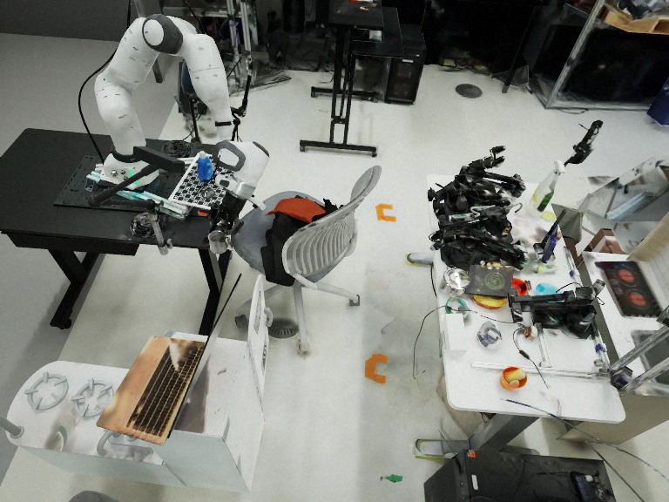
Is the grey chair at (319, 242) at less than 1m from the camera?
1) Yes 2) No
2
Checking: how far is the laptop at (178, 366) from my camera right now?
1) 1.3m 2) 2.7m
1
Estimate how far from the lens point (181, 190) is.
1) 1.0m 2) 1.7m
2
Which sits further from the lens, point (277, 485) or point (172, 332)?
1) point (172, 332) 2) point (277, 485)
2
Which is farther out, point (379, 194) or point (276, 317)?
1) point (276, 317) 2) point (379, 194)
2
